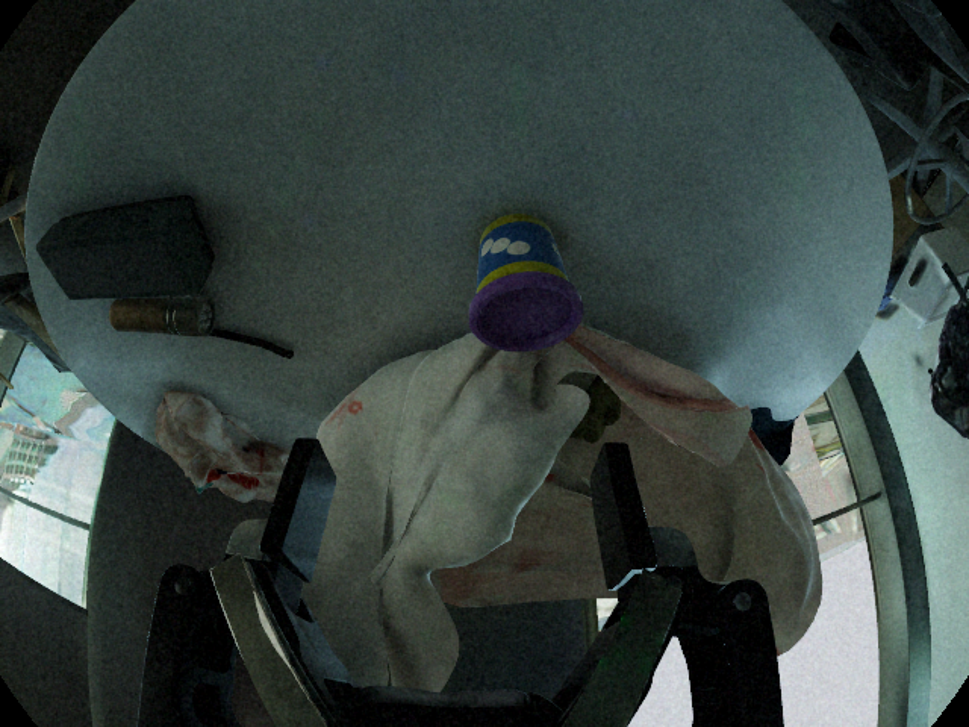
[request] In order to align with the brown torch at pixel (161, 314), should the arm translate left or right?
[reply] left
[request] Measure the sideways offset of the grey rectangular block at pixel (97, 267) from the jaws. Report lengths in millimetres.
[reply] left: 211
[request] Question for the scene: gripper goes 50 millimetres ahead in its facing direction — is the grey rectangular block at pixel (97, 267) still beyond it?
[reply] yes
